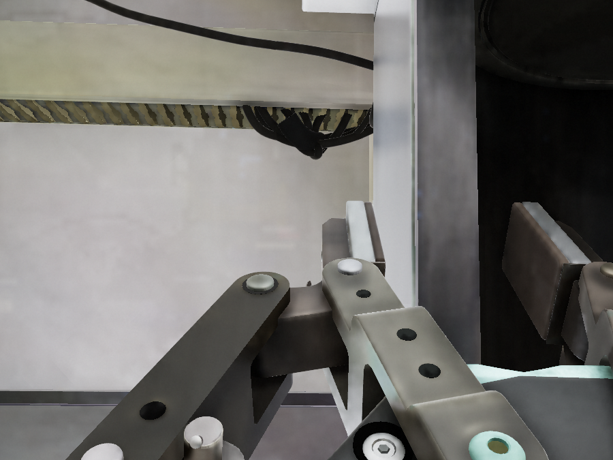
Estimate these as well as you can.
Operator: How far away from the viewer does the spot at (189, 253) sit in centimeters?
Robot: The camera is 44.3 cm from the spot at (189, 253).
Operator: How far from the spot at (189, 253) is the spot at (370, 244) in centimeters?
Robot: My estimate is 32.7 cm.
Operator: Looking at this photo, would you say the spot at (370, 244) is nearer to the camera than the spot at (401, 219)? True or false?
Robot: true
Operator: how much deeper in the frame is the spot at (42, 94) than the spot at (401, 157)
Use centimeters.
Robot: Roughly 20.4 cm.
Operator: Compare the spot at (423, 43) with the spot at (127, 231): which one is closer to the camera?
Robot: The spot at (423, 43) is closer to the camera.
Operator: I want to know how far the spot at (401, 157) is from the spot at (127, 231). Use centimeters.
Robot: Roughly 31.2 cm.
